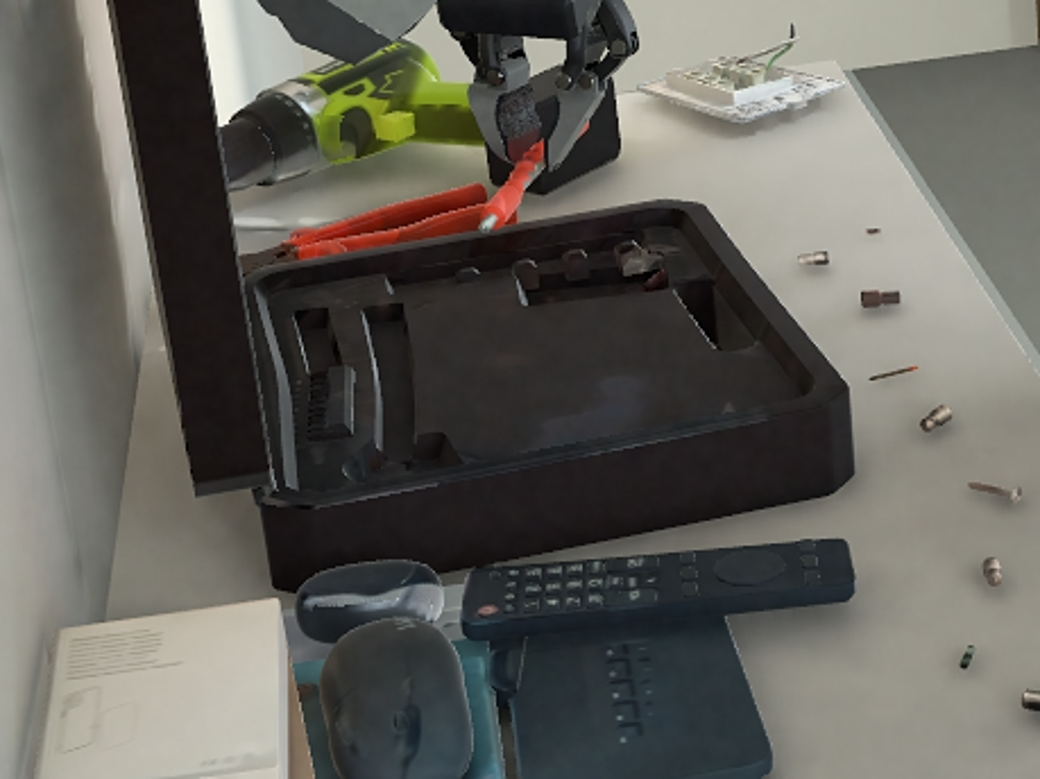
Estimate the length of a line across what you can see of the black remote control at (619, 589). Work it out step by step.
Real size ≈ 16.1 cm
Opposite edges: (462, 606), (851, 565)
Apparent size = sqrt((851 - 462)^2 + (606 - 565)^2) = 391 px
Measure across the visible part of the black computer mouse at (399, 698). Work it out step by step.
Real size ≈ 5.8 cm
Opposite edges: (320, 698), (466, 698)
Apparent size = 466 - 320 = 146 px
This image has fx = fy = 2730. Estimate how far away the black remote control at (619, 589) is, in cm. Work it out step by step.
Depth = focal length * real size / apparent size = 2730 * 16.1 / 391 = 112.4 cm
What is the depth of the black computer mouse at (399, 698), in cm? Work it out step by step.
Depth = focal length * real size / apparent size = 2730 * 5.8 / 146 = 108.5 cm
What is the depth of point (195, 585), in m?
1.21
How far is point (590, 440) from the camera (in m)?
1.21
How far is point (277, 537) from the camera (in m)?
1.19
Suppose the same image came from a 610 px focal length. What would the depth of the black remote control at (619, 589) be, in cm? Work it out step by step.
Depth = focal length * real size / apparent size = 610 * 16.1 / 391 = 25.1 cm
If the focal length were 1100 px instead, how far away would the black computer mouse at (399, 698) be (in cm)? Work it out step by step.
Depth = focal length * real size / apparent size = 1100 * 5.8 / 146 = 43.7 cm
